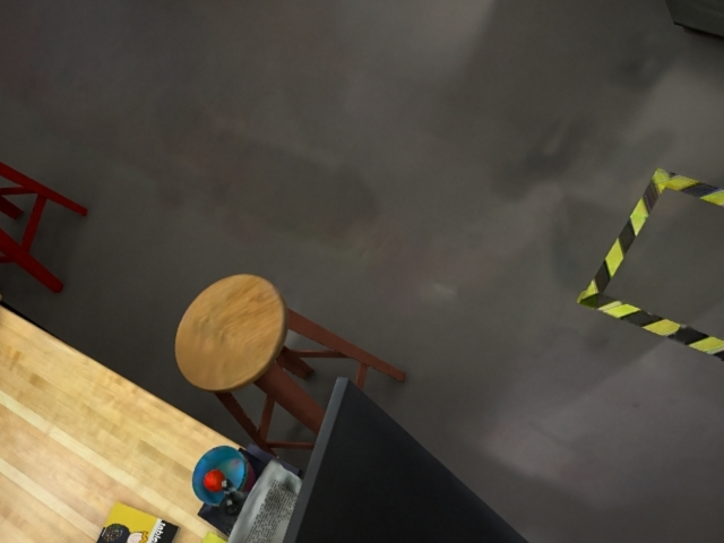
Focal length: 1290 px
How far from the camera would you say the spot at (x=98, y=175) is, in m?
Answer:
4.86
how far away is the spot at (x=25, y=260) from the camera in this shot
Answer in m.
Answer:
4.53
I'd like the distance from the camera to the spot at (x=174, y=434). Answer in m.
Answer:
2.84
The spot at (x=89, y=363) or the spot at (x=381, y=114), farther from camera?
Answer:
spot at (x=381, y=114)
